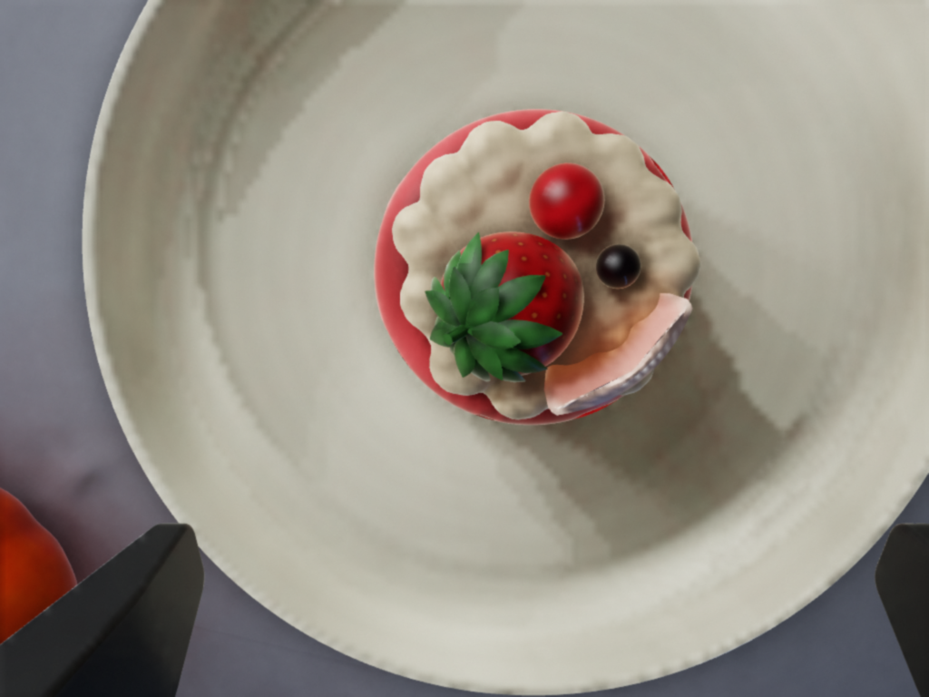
Give me the range from the camera to the cake at pixel (495,298). Answer: 104 millimeters
What's the actual width across the cake at pixel (495,298)? Answer: 62 millimeters
